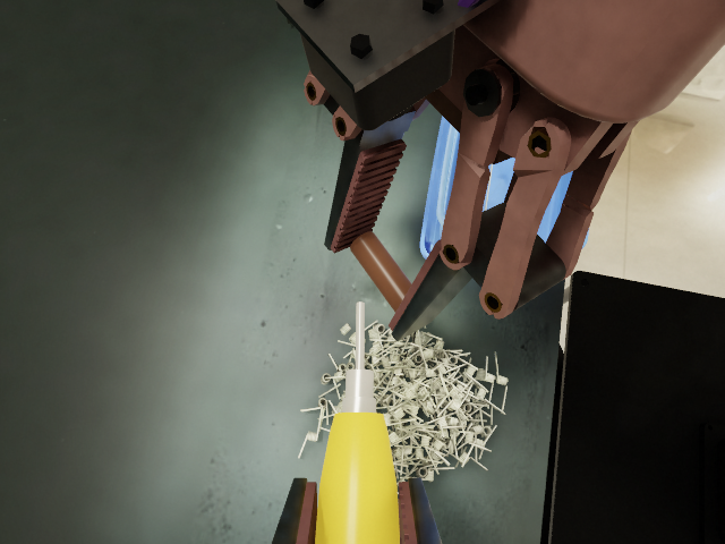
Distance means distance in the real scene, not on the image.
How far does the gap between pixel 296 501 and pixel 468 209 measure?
95 millimetres

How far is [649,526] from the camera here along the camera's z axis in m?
0.690

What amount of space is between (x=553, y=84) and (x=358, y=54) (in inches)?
1.50

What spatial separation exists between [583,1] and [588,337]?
0.764 meters

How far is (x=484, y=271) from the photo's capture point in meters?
0.145

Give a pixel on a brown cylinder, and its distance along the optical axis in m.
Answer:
(377,268), 0.213 m

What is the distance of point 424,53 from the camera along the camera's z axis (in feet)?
0.314

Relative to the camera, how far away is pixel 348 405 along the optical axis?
162mm

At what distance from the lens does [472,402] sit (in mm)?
248

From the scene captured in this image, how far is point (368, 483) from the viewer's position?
147 mm

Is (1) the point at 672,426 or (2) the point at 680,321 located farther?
(2) the point at 680,321

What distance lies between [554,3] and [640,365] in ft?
2.596

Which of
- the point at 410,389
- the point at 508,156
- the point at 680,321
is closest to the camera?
the point at 508,156

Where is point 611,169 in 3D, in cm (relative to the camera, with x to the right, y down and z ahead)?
(6.4, -2.6, 12.9)

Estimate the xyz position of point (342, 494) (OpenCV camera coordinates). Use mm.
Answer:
(-6, 64, 146)

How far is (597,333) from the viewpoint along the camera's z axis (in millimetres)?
772

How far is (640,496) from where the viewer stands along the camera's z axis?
0.702 metres

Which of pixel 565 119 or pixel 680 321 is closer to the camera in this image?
pixel 565 119
